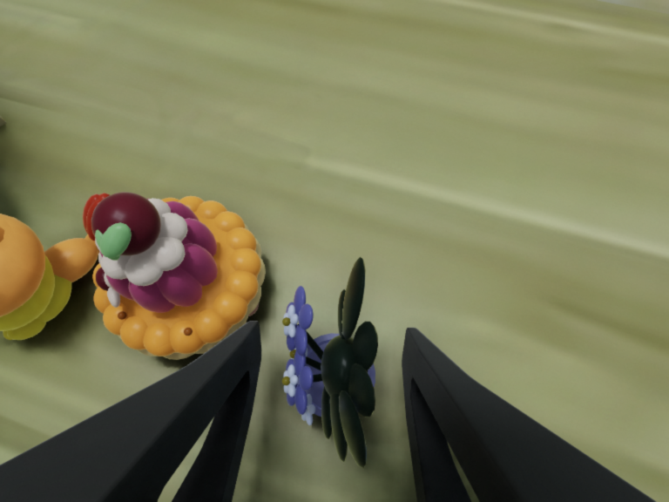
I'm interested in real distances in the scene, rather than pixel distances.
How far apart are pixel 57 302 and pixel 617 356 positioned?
0.204 meters

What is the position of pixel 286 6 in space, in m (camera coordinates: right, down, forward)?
(-0.028, -0.140, 0.218)

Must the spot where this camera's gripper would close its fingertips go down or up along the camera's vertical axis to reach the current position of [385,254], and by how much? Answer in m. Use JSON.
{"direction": "up", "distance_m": 0.026}

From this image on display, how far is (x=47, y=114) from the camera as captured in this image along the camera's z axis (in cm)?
18.6

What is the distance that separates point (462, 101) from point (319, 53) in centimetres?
7.9

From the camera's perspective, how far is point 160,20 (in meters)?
0.213

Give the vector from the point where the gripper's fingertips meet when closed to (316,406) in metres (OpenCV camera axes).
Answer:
(-0.005, 0.022, 0.005)

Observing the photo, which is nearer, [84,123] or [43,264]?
[43,264]

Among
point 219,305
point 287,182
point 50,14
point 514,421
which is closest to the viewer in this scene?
point 514,421

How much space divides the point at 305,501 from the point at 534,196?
14.9 cm

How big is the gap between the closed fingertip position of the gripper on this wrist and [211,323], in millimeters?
38

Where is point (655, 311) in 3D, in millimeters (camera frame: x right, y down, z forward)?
(123, 23, 145)

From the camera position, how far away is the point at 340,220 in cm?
16.2

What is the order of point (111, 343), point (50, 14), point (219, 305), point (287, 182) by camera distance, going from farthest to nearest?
1. point (50, 14)
2. point (287, 182)
3. point (111, 343)
4. point (219, 305)

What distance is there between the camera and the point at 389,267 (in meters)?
0.153

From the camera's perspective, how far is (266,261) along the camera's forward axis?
0.507 feet

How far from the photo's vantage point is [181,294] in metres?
0.109

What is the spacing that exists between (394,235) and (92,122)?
0.155m

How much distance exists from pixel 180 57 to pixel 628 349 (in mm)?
243

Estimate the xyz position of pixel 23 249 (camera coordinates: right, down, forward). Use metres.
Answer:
(-0.097, 0.000, 0.118)

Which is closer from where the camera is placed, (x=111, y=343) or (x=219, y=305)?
(x=219, y=305)

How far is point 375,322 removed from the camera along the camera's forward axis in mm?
144

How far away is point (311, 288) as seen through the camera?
0.491 ft

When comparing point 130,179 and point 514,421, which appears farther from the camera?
point 130,179

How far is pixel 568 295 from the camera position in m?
0.148

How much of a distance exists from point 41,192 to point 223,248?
10.4 centimetres

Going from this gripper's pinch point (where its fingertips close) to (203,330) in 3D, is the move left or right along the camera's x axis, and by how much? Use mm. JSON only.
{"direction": "left", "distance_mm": 40}
